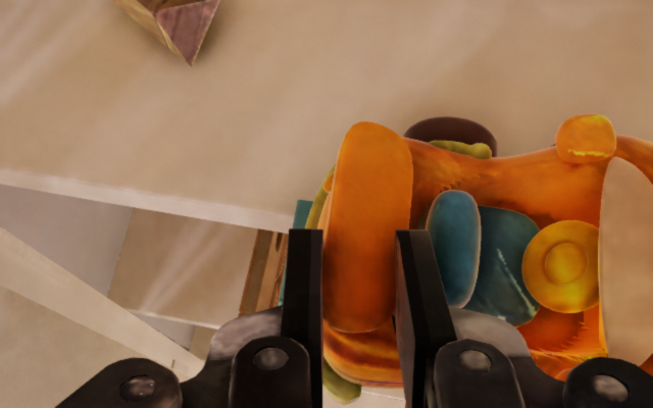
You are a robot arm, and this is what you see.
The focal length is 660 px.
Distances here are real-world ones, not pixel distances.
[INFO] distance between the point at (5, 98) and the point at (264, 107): 3.8 in
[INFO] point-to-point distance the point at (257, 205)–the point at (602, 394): 5.9 in
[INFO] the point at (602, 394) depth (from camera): 3.6 in
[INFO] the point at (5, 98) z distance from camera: 9.5 in
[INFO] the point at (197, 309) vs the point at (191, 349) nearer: the point at (197, 309)
